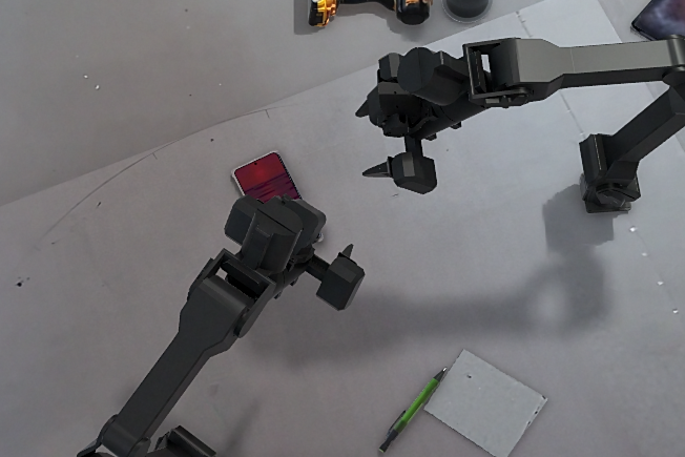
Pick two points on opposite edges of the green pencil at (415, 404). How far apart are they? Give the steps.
True size ≈ 15.5 cm
Opposite edges: (380, 449), (446, 366)
Size in the image = √((446 − 380)² + (449 − 366)²) = 106 px
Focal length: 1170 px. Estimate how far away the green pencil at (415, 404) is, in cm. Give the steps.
Depth = focal length × true size ÷ size in the image = 1170 × 15.5 ÷ 106 = 171.1 cm
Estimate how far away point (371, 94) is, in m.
1.486
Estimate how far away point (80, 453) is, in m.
1.343
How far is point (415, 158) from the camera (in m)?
1.489
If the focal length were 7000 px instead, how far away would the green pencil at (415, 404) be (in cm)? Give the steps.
Depth = focal length × true size ÷ size in the image = 7000 × 15.5 ÷ 106 = 1023.6 cm
